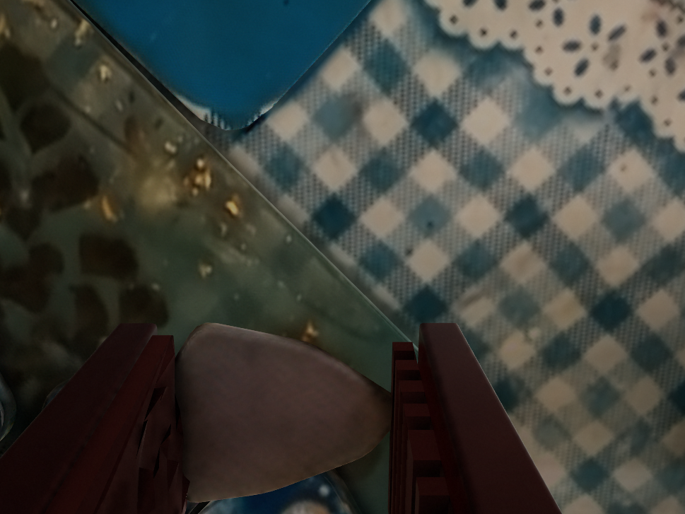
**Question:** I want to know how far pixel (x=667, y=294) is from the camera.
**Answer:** 16.2cm

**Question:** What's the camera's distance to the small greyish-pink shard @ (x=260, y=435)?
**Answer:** 7.1cm

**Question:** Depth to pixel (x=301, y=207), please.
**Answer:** 15.8cm

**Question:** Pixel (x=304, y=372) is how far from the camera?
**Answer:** 6.9cm

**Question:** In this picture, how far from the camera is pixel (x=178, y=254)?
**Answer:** 15.7cm

